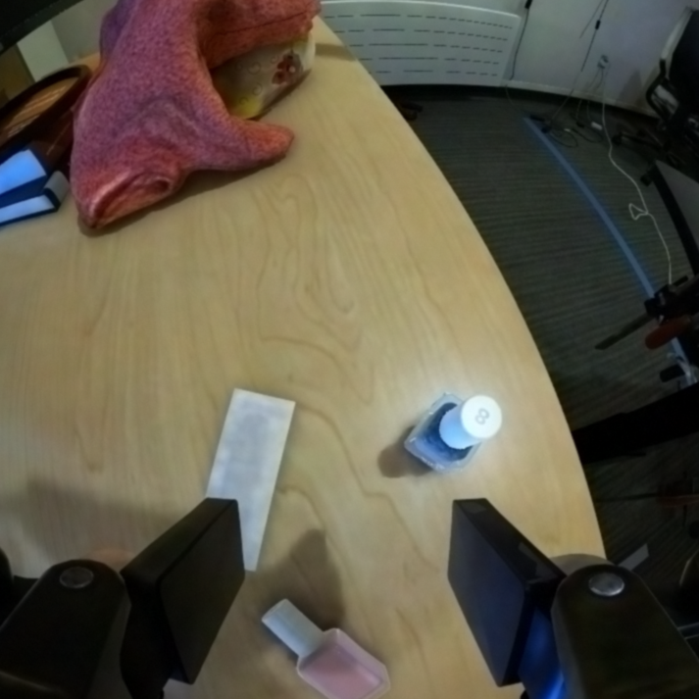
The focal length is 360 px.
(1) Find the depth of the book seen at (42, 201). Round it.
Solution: 23 cm
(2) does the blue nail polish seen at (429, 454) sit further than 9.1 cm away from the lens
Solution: yes
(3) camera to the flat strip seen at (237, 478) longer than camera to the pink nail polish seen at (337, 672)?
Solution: yes
